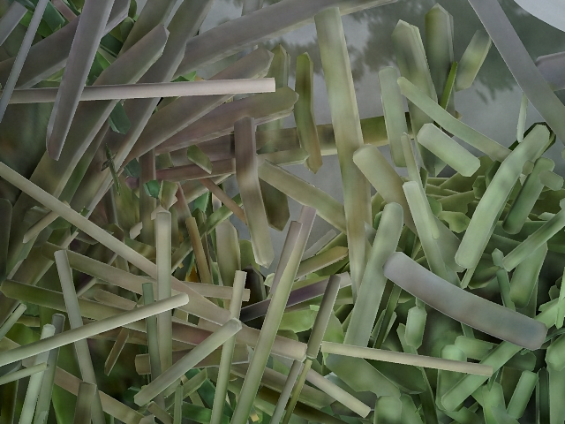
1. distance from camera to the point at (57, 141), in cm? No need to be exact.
48
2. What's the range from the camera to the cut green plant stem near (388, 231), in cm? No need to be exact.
59
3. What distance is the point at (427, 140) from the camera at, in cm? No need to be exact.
59
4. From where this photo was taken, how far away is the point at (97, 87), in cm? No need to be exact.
51
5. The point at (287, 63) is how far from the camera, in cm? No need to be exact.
62
